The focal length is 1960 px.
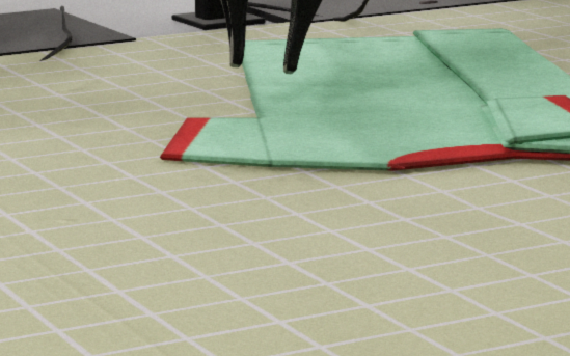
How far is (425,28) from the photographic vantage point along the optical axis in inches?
63.38

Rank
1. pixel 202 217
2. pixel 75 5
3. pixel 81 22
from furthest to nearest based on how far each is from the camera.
pixel 75 5 → pixel 81 22 → pixel 202 217

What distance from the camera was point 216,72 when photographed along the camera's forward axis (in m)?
1.45

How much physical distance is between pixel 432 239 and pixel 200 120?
0.938ft

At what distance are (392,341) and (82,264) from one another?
192 millimetres

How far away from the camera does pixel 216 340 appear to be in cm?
87.8

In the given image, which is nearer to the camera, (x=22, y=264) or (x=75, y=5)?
(x=22, y=264)

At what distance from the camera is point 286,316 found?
91.1cm

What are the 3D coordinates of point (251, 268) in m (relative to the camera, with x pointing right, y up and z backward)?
(-0.017, -0.045, -0.982)

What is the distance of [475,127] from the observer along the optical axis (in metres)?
1.25

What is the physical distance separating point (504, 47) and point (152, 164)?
39.8 centimetres

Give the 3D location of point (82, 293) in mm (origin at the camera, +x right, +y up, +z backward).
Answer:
(-98, -56, -946)

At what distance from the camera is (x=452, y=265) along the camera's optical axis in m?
0.98

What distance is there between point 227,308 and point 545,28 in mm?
748

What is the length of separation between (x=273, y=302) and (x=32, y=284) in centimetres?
12.2

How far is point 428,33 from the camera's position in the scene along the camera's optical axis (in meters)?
1.54

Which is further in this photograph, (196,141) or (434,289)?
(196,141)

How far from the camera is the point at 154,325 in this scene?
0.90 m

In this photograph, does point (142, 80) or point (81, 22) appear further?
point (81, 22)

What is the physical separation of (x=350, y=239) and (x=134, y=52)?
530mm

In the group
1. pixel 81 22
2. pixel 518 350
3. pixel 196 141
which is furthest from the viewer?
pixel 81 22

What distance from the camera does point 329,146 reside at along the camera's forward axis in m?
1.20

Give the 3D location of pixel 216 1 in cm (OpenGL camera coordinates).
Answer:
(-5.8, 14.9, -165.2)
